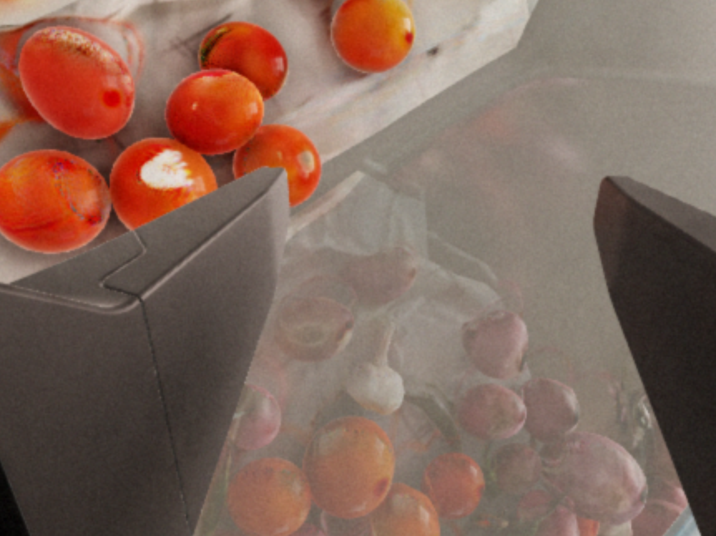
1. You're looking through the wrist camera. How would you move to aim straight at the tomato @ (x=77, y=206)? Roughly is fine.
Left by 15 centimeters / down by 8 centimeters
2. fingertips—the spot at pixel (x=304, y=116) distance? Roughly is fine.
Roughly 27 centimeters
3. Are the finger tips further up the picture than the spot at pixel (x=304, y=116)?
No
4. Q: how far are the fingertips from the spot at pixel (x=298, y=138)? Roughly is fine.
Roughly 23 centimeters
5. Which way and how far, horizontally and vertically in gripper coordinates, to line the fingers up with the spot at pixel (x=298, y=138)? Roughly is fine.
Left by 6 centimeters / down by 8 centimeters
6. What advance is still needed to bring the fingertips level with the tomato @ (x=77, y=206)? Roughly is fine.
Roughly 14 centimeters
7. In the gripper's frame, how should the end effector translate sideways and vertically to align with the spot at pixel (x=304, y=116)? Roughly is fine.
Left by 7 centimeters / down by 8 centimeters
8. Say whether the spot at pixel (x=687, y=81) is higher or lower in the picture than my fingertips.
Higher
